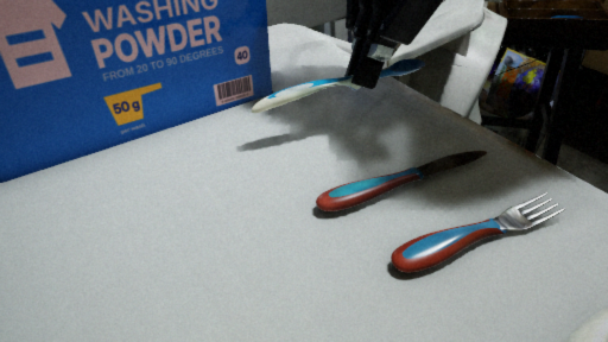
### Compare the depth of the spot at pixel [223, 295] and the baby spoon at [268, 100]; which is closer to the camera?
the spot at pixel [223, 295]

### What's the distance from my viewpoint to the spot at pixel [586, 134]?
roughly 1957 mm

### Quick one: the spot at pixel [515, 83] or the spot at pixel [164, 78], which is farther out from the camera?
the spot at pixel [515, 83]

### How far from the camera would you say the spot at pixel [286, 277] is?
roughly 282 mm

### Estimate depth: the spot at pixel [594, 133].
roughly 1960 mm

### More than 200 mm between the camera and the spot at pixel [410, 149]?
yes

